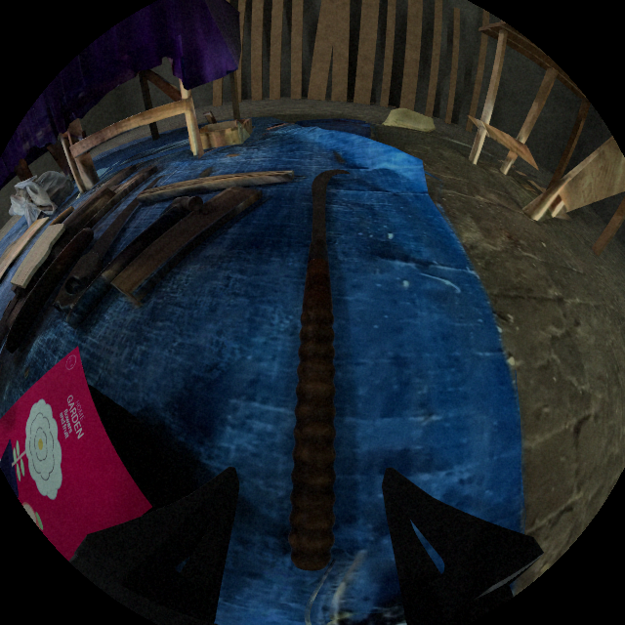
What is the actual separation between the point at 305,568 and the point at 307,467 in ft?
0.284

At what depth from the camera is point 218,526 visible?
66mm

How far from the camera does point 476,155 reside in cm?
66.7

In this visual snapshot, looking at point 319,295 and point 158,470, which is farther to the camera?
point 319,295

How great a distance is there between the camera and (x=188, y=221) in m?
0.342

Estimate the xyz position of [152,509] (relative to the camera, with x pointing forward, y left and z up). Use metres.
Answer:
(0.094, 0.104, -0.128)

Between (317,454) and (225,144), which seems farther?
(225,144)

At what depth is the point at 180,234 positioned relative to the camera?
321 millimetres

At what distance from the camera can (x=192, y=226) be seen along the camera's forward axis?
333 mm

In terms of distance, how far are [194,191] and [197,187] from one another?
14 mm

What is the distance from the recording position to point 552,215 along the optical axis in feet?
1.479

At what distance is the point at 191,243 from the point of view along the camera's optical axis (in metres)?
0.314

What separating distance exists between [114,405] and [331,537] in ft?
0.703

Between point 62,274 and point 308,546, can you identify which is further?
point 62,274

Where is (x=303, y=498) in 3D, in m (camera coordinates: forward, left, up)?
(0.134, 0.007, -0.131)

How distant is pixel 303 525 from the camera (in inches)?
4.77

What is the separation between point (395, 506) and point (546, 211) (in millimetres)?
888

